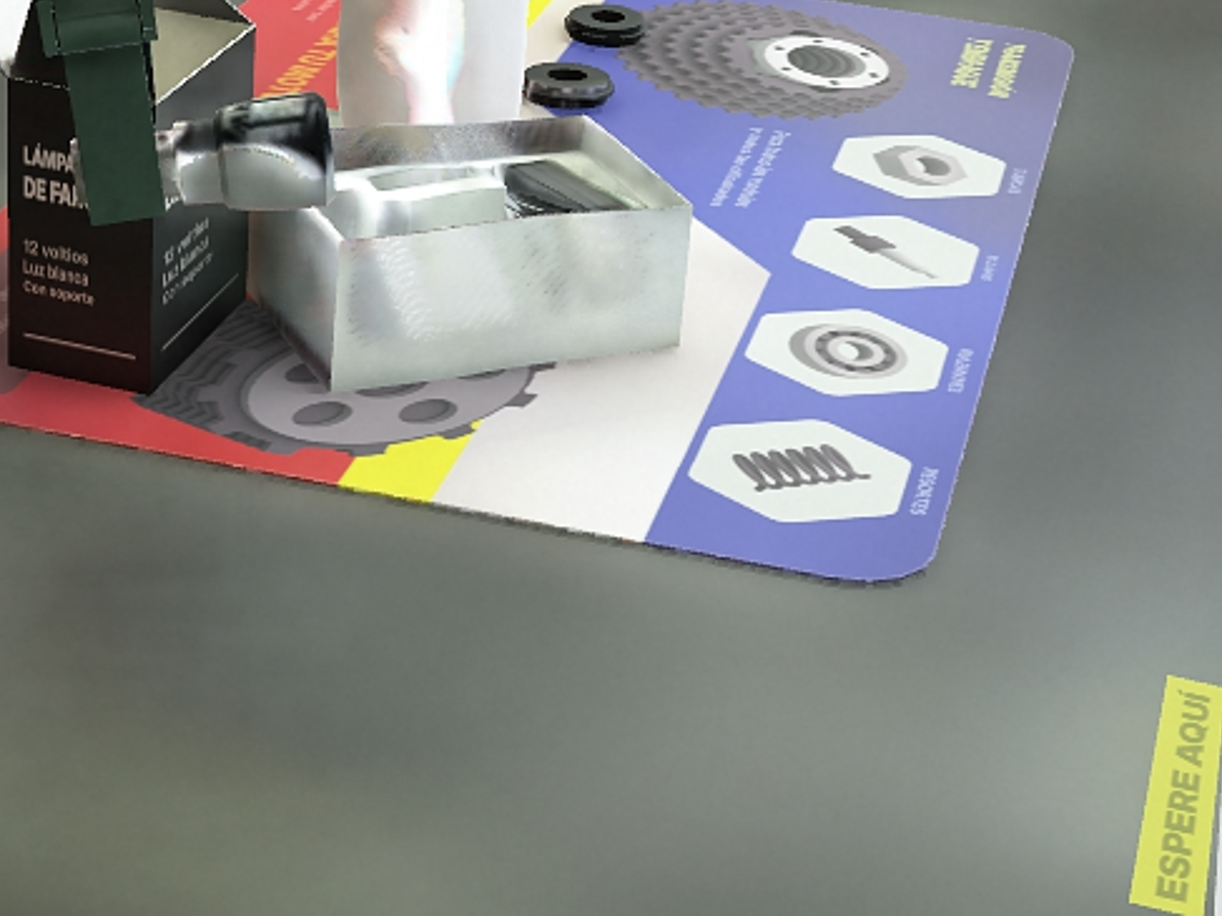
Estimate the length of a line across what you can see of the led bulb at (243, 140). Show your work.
Physical size ≈ 3.4 cm
Opposite edges: (239, 103), (251, 210)
Size in pixels = √((251 − 239)² + (210 − 103)²) = 108 px
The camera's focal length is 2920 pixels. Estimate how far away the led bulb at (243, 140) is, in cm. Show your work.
Distance from the camera = focal length × physical size / size in pixels = 2920 × 3.4 / 108 = 91.9 cm
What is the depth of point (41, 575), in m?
0.905
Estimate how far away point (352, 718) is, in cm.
84.3
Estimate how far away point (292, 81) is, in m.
1.319
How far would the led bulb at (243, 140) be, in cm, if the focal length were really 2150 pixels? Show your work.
Distance from the camera = focal length × physical size / size in pixels = 2150 × 3.4 / 108 = 67.7 cm
